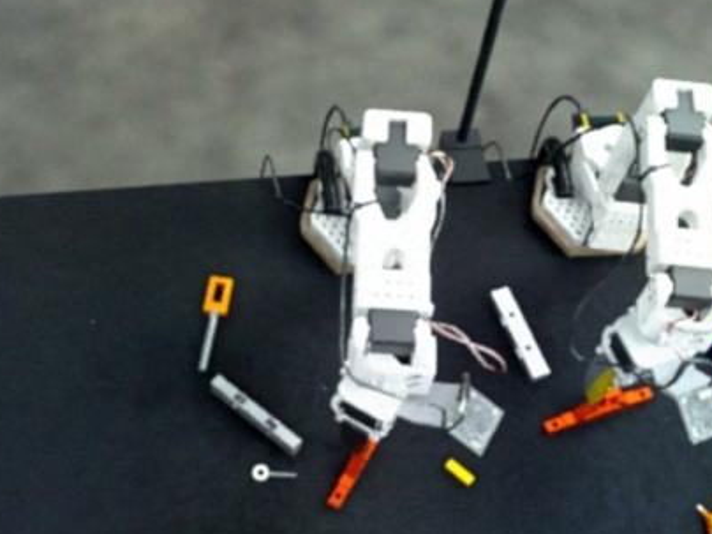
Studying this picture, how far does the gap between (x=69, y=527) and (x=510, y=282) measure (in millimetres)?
462

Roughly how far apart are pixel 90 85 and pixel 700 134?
148.4 cm

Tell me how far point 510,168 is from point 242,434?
40.1cm

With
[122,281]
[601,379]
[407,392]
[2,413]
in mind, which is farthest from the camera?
[122,281]

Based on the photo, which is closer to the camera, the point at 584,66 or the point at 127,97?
the point at 127,97

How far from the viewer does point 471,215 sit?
108.1cm

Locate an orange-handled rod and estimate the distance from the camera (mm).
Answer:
(219,307), 997 mm

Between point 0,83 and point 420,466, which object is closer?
point 420,466

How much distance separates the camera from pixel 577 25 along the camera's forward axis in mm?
2258

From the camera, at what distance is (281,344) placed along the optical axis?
0.991 m

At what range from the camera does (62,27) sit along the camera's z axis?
2.138m

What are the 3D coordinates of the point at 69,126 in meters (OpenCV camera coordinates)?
(-0.533, -0.263, 2.018)

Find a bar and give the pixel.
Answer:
(284, 436)

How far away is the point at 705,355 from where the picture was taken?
1.021m

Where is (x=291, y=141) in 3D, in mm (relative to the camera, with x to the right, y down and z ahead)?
(-122, -238, 2042)

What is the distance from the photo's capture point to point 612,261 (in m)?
1.067

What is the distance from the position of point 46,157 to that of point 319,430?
1.207m

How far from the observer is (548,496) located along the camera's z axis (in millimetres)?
936

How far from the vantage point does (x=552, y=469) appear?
37.37 inches
